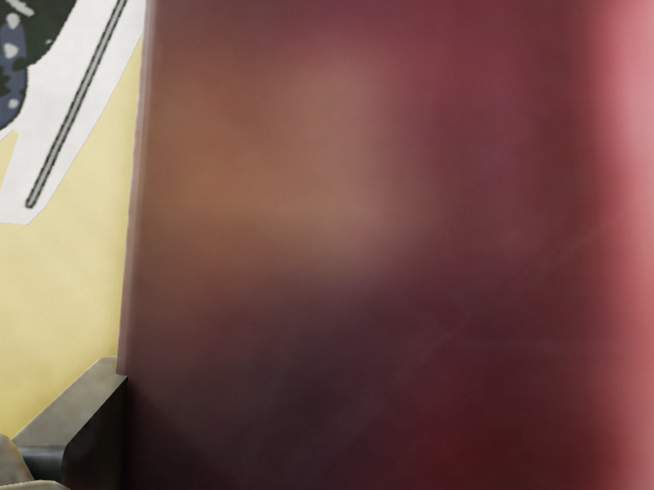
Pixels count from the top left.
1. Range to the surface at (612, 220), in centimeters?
About 10.8cm from the camera.
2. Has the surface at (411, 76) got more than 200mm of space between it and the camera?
No
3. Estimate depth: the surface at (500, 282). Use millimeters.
It's 107mm away.
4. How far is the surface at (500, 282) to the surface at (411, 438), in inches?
Best guess: 0.8in.
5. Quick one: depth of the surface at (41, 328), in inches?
The camera is 5.3in from the surface at (41, 328).
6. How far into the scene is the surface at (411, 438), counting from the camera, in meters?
0.102m from the camera.
